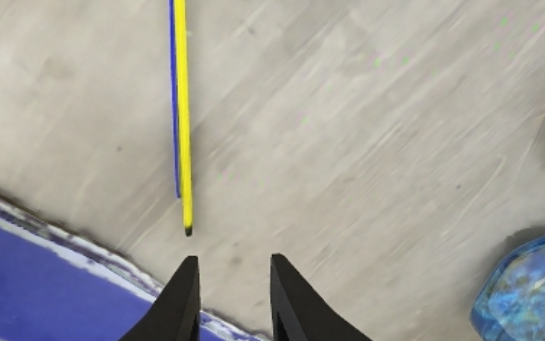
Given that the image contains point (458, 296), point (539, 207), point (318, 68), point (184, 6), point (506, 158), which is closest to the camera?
point (184, 6)

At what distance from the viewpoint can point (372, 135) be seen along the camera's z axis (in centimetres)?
20.2

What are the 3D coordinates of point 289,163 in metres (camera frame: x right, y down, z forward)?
(0.007, -0.003, 0.200)

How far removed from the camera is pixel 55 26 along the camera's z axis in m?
0.149

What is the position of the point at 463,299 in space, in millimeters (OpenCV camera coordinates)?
(115, 79, 277)

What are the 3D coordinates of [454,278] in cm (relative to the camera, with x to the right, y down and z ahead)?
(10.5, 6.3, 26.5)

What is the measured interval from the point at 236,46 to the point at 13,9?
80 mm

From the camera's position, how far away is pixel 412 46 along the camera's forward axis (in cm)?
18.5

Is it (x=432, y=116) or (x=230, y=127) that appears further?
(x=432, y=116)

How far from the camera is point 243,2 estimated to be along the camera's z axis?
161 mm

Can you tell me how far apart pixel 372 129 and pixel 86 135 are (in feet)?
0.406

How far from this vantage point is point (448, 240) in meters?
0.248

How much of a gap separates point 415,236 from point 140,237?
14.4cm

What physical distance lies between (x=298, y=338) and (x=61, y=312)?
0.171m

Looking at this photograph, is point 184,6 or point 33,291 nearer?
point 184,6

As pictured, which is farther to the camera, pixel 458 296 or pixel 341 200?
pixel 458 296

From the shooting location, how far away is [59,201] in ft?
0.600

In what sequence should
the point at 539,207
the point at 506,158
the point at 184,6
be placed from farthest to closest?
the point at 539,207 > the point at 506,158 > the point at 184,6

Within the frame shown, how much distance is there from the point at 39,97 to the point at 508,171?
0.220 m

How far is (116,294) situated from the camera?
207 millimetres

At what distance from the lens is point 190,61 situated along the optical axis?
0.546 ft

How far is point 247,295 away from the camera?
0.776ft

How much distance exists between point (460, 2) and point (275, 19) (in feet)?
0.243
